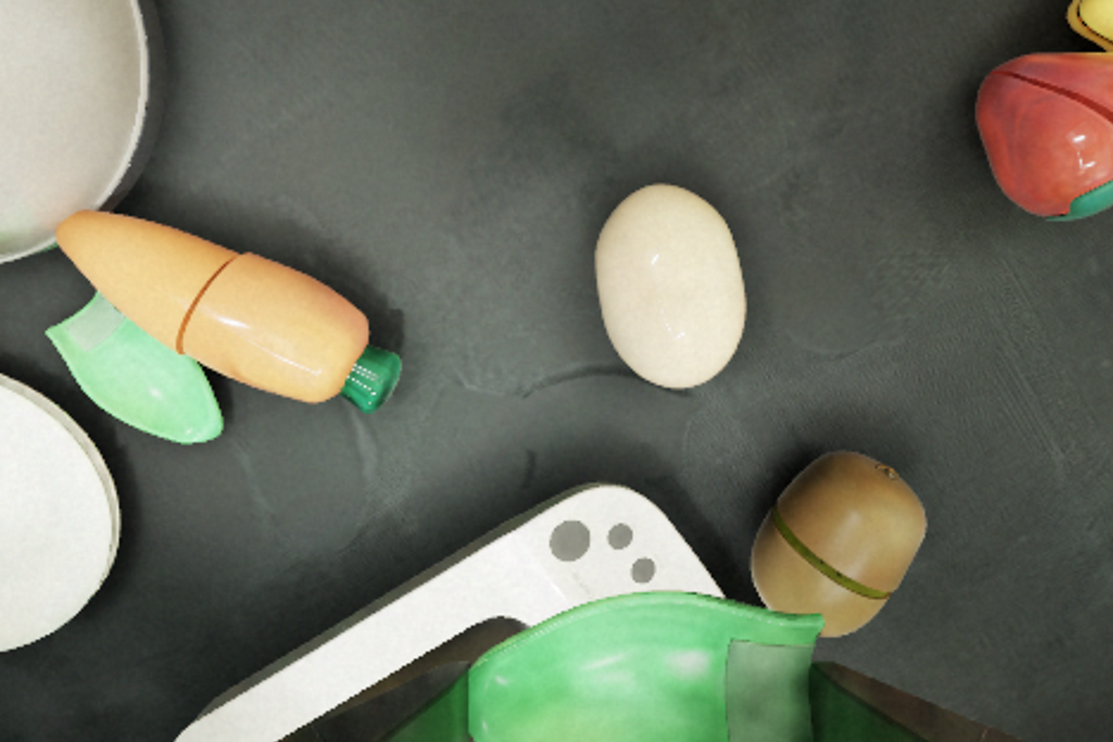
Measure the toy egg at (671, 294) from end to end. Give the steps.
Actual size ≈ 5.9 cm
Edge pixels: (653, 185), (687, 387)
Size in pixels = sqrt((687 - 653)^2 + (387 - 185)^2) = 205 px
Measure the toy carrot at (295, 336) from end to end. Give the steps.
Actual size ≈ 5.9 cm
Edge pixels: (200, 298), (399, 378)
Size in pixels = sqrt((399 - 200)^2 + (378 - 298)^2) = 214 px
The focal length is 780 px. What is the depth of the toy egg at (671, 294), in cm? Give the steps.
Depth = focal length * actual size / size in pixels = 780 * 5.9 / 205 = 22.4 cm
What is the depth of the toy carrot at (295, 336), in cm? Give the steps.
Depth = focal length * actual size / size in pixels = 780 * 5.9 / 214 = 21.5 cm
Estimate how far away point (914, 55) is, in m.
0.25
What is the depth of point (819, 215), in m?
0.26
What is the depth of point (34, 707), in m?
0.28
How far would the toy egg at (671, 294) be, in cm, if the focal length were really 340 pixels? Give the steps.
Depth = focal length * actual size / size in pixels = 340 * 5.9 / 205 = 9.8 cm
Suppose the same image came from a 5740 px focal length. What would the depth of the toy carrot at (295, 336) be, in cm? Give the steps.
Depth = focal length * actual size / size in pixels = 5740 * 5.9 / 214 = 158.3 cm
